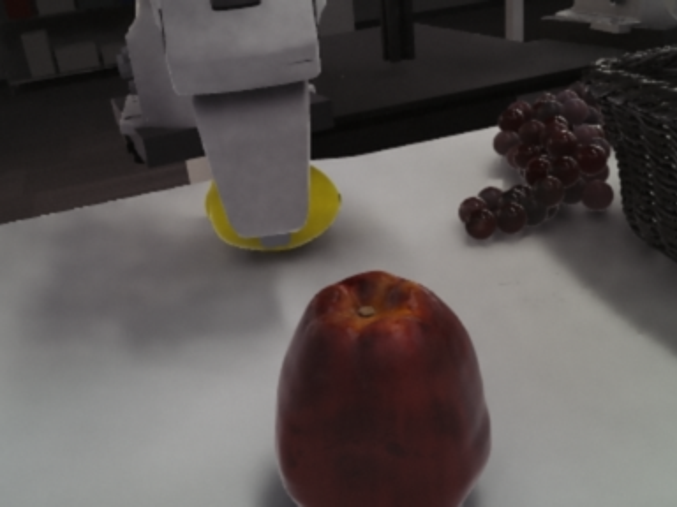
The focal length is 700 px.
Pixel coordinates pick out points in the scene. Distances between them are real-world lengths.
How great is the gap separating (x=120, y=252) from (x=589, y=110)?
14.10 inches

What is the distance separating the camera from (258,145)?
30.5cm

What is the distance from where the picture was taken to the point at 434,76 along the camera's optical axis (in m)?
0.80

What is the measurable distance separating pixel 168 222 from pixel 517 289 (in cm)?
26.6

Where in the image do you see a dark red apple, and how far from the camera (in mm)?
[360,340], 201 mm

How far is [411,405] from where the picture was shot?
198 mm

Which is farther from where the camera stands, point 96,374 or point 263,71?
point 96,374

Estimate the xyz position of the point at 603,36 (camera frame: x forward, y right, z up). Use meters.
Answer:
(0.831, 0.310, 0.255)

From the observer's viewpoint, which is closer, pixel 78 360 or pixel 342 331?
pixel 342 331

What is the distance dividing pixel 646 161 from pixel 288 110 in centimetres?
19.3

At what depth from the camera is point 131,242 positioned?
490 mm

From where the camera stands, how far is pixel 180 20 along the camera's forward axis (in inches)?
11.49

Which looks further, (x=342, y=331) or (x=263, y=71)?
(x=263, y=71)

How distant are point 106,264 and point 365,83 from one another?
440 mm

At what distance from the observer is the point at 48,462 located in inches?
11.18

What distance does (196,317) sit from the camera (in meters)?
0.38

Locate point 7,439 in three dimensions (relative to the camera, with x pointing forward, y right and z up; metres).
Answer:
(0.300, -0.144, -0.081)

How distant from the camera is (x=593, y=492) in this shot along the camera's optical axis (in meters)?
0.24
